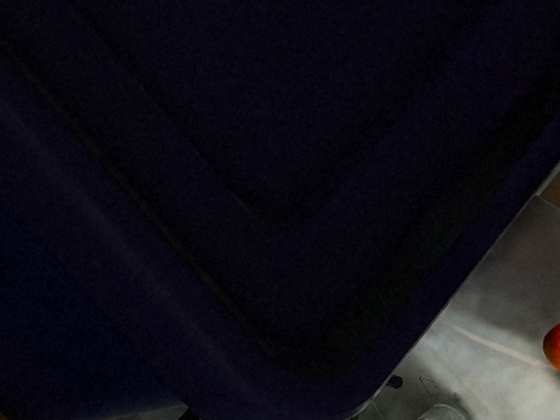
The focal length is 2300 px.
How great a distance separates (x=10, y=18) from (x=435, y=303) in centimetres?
18.9

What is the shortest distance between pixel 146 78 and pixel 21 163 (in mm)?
71

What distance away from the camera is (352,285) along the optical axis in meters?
0.844

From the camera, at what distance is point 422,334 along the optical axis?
2.770 ft

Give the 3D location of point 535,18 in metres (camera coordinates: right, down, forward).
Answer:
(0.105, -0.078, 0.946)

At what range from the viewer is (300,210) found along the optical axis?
847 mm

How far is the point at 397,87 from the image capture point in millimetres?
898

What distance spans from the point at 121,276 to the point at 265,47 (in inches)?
4.92

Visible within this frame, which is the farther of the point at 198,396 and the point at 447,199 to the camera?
the point at 447,199

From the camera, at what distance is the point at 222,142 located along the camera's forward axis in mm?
839

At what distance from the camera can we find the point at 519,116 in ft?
3.008

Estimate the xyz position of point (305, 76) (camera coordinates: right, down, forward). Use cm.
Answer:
(1.0, -5.0, 87.2)

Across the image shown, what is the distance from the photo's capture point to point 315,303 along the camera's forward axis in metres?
0.831

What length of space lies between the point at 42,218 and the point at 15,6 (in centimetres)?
7.5

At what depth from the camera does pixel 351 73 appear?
0.886 meters

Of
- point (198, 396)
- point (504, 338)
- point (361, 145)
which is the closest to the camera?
point (198, 396)

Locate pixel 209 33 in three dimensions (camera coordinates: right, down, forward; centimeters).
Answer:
(-2.6, -6.5, 85.2)

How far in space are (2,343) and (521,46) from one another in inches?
9.48

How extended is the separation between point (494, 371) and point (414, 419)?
53 mm

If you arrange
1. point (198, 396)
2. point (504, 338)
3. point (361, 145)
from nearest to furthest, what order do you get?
point (198, 396), point (361, 145), point (504, 338)

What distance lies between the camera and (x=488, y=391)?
95.2cm
